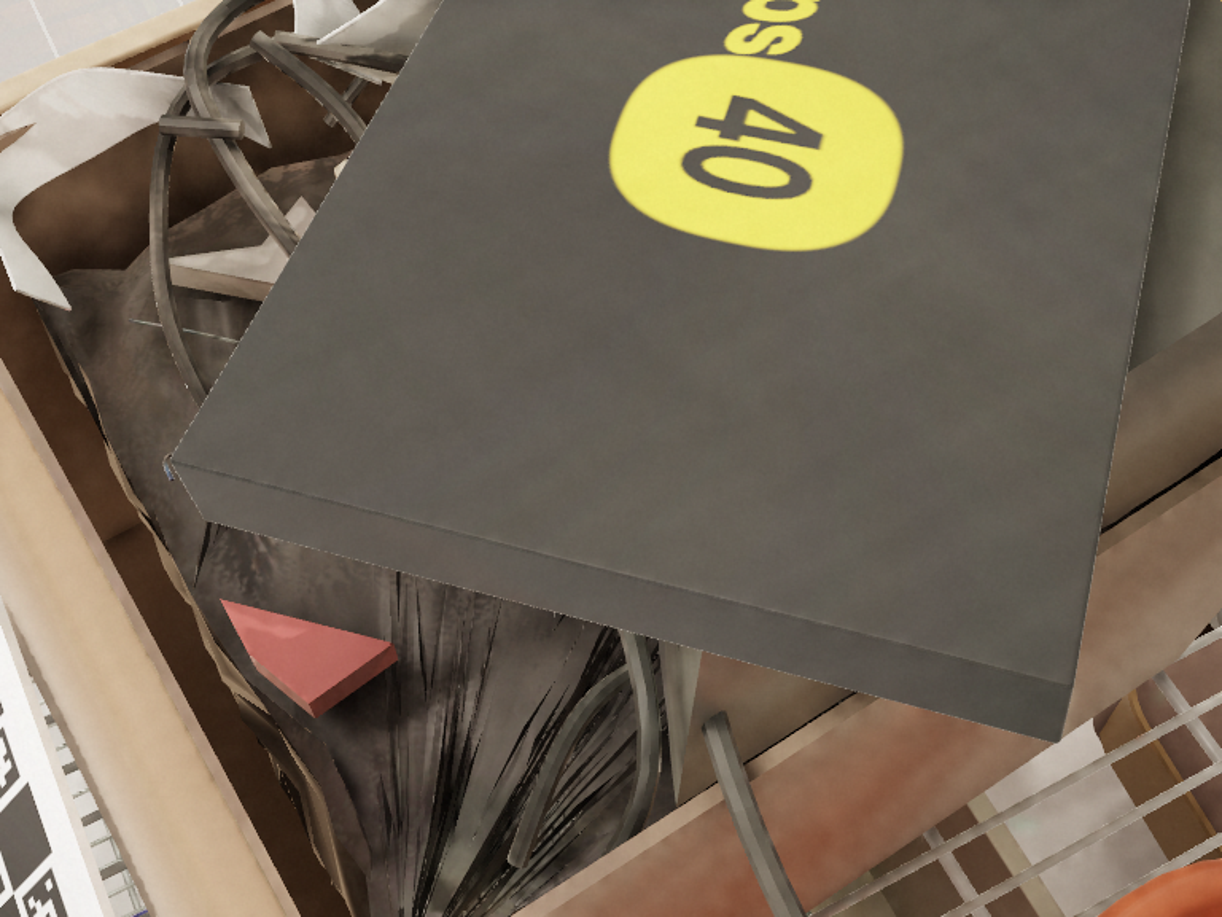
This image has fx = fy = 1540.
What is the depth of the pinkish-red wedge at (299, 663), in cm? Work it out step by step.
True size ≈ 1.8 cm
Edge pixels: (291, 698), (310, 622)
Size in the image = √((310 - 291)² + (698 - 622)²) = 78 px
Distance = focal length × true size / size in the image = 1540 × 1.8 / 78 = 35.5 cm
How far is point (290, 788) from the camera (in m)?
0.41
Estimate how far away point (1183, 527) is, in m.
0.37
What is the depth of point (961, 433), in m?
0.27
